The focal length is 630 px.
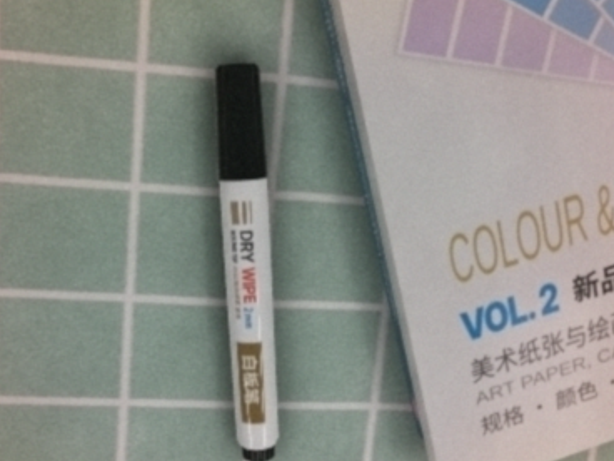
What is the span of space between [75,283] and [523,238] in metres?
0.153

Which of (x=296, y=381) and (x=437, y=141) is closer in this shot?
(x=437, y=141)

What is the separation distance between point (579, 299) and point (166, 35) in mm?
168

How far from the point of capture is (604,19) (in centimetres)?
21.6

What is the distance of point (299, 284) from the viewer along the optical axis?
9.00 inches

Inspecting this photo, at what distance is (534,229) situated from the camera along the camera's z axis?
0.729ft

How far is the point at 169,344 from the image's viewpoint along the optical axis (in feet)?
0.725

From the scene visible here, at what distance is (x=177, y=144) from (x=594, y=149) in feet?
0.459

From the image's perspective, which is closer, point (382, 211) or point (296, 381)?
point (382, 211)

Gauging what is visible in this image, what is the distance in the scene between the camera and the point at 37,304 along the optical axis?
0.685 ft

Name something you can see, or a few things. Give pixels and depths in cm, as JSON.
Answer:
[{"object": "blue spined book", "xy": [364, 177], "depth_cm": 22.2}]

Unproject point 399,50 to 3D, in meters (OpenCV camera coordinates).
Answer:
(0.028, -0.056, 0.203)

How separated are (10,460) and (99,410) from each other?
0.119 feet

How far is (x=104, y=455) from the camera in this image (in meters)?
0.221

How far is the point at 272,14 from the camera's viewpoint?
8.38 inches

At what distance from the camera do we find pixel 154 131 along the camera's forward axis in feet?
0.686

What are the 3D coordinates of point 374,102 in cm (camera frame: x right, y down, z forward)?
(2.1, -4.0, 20.4)
